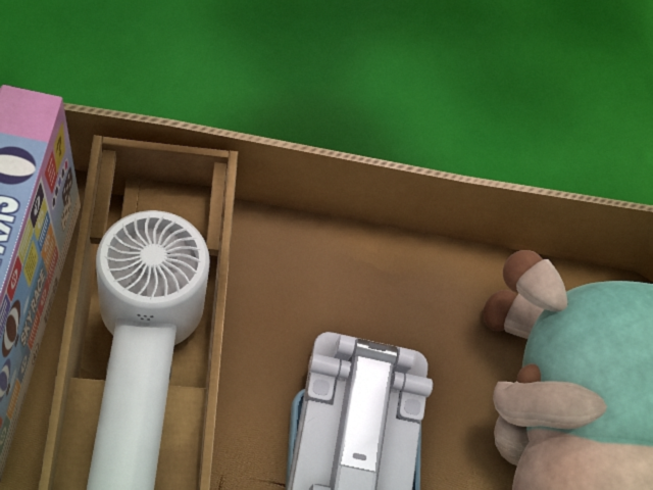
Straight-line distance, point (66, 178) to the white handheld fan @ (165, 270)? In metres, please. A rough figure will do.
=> Approximately 0.09 m.
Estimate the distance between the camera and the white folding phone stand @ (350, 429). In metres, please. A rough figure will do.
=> Approximately 0.51 m.
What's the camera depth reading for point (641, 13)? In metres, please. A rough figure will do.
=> Approximately 0.70 m.
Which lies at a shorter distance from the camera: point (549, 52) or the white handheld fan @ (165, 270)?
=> The white handheld fan @ (165, 270).
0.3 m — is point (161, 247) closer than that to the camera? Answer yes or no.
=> No.
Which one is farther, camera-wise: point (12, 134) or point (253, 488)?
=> Point (253, 488).
